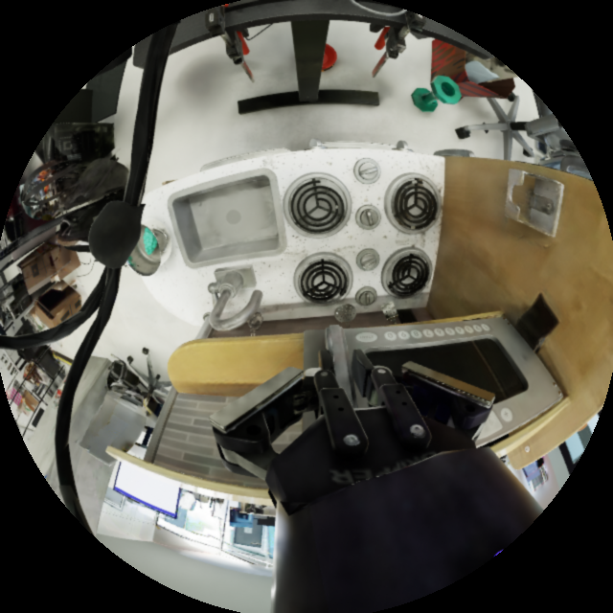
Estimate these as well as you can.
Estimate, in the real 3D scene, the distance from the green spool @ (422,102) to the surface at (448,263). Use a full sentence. The segment joining the green spool @ (422,102) and the surface at (448,263) has a length of 86.0 centimetres.
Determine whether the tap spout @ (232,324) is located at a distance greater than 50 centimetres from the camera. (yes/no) no
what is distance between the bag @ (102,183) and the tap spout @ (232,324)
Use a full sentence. As the crow flies, the bag @ (102,183) to the tap spout @ (232,324) is 99.4 centimetres.
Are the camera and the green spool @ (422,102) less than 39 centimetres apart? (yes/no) no
